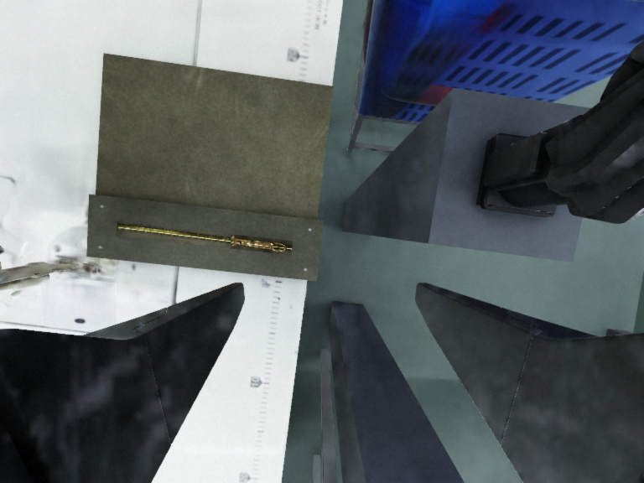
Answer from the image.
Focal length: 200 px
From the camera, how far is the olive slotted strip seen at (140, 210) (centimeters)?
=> ~17.7cm
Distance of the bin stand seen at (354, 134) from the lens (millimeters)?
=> ~679mm
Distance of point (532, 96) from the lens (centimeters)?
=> ~38.8cm
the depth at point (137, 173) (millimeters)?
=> ~178mm
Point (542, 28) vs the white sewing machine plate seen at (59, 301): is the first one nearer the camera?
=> no
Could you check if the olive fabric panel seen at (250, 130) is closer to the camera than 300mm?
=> yes
